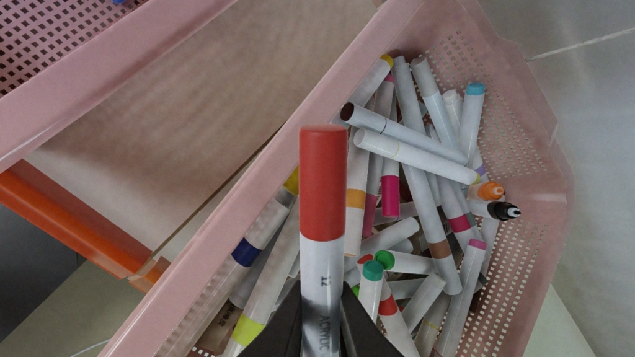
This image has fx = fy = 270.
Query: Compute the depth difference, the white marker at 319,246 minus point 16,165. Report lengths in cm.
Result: -7.7 centimetres
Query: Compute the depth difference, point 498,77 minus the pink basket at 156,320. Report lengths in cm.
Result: 10.5 centimetres
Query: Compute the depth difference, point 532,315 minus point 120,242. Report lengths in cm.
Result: 5.3 centimetres
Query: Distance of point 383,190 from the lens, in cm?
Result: 21.0 centimetres
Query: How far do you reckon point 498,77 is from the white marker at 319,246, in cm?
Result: 21.4 centimetres
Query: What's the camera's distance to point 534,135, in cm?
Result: 23.2 centimetres
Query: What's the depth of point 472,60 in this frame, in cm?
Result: 20.7 centimetres
